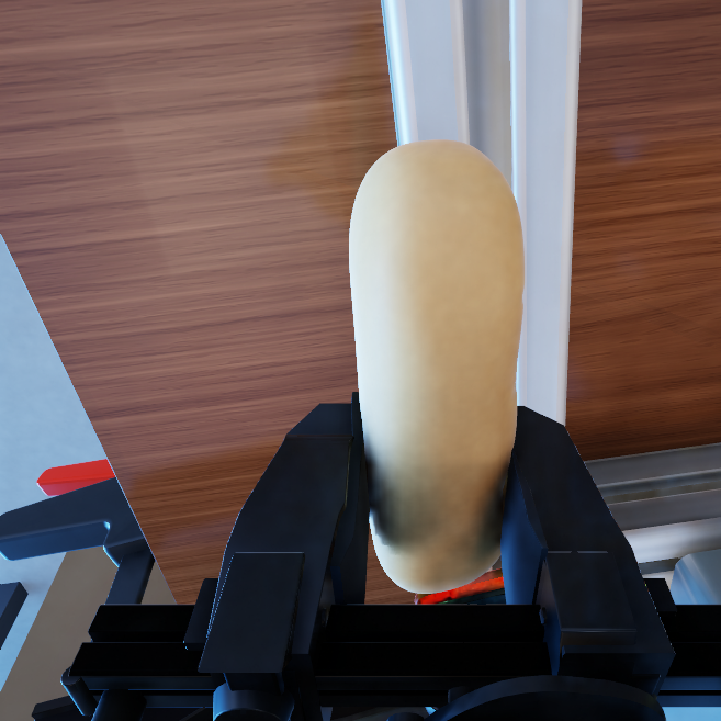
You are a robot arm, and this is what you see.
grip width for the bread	2.5 cm.
